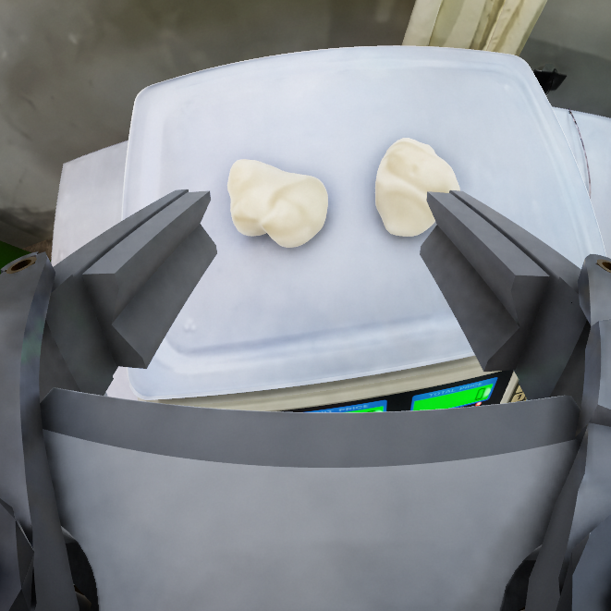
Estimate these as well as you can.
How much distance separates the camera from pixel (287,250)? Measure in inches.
approximately 7.5 in
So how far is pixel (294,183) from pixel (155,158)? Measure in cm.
approximately 11.0 cm
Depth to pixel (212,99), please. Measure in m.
approximately 0.210 m
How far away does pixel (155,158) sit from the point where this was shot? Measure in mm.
approximately 207 mm
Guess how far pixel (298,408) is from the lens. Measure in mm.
approximately 207 mm
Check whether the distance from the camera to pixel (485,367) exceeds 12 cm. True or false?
false
